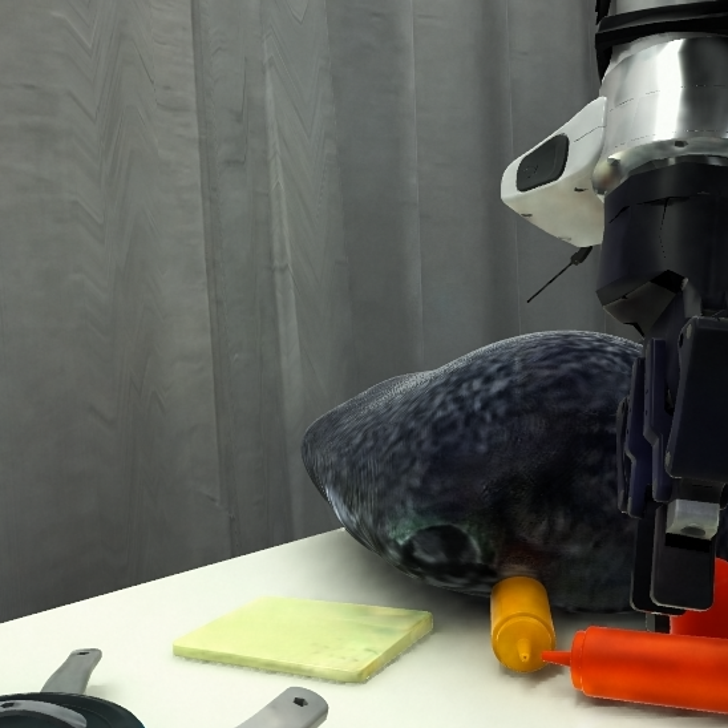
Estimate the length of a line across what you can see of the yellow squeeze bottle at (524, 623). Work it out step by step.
True span ~ 3.4 cm
Edges: (491, 625), (552, 623)
Apparent span = sqrt((552 - 491)**2 + (625 - 623)**2) = 61 px
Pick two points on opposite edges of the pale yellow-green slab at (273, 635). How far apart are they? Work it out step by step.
True span ~ 13.9 cm
Edges: (199, 628), (406, 648)
Apparent span = sqrt((406 - 199)**2 + (648 - 628)**2) = 208 px
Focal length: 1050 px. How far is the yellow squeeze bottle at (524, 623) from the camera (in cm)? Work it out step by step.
Depth = focal length * true span / apparent span = 1050 * 3.4 / 61 = 58.5 cm
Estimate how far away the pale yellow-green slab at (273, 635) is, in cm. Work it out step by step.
Depth = focal length * true span / apparent span = 1050 * 13.9 / 208 = 70.2 cm
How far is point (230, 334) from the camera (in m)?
1.255
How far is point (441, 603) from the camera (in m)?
0.747
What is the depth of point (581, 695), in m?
0.562
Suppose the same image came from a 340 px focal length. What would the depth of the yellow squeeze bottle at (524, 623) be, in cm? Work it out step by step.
Depth = focal length * true span / apparent span = 340 * 3.4 / 61 = 19.0 cm
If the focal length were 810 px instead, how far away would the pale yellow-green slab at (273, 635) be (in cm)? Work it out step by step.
Depth = focal length * true span / apparent span = 810 * 13.9 / 208 = 54.1 cm
